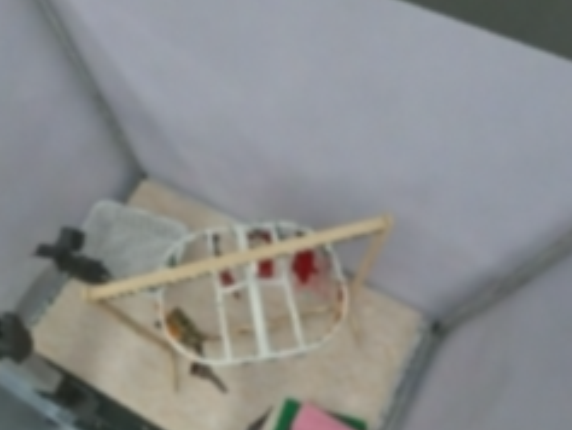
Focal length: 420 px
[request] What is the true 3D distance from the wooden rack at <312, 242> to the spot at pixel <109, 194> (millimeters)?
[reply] The wooden rack at <312, 242> and the spot at pixel <109, 194> sit about 1023 mm from each other.
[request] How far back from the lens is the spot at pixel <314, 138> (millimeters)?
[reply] From where the picture was taken, the spot at pixel <314, 138> is about 938 mm away.
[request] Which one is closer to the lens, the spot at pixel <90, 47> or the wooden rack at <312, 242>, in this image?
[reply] Of the spot at pixel <90, 47> and the wooden rack at <312, 242>, the lower depth value goes to the wooden rack at <312, 242>.
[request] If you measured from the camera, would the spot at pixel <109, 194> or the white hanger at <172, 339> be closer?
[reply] Out of the spot at pixel <109, 194> and the white hanger at <172, 339>, closest to the camera is the white hanger at <172, 339>.
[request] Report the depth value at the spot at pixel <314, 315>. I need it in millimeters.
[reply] The spot at pixel <314, 315> appears at a camera distance of 1325 mm.
